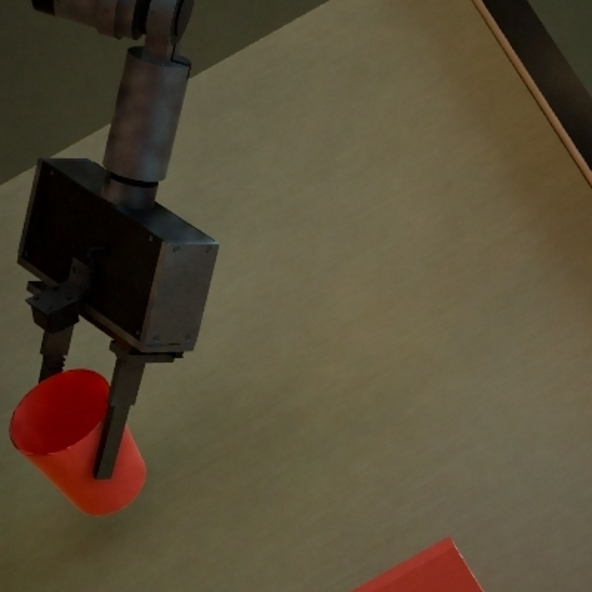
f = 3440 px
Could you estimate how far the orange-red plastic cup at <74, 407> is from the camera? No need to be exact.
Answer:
Roughly 2.4 m.
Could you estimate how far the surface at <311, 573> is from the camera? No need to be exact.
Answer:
Roughly 2.3 m.
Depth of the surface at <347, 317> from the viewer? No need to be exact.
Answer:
Roughly 2.5 m.
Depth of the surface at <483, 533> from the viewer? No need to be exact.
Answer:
Roughly 2.3 m.
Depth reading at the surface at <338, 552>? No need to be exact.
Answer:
Roughly 2.3 m.
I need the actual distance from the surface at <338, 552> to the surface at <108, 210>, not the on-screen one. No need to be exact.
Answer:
Roughly 0.3 m.
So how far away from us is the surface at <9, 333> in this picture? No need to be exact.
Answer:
Roughly 2.6 m.
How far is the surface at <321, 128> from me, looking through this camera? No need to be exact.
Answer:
Roughly 2.6 m.
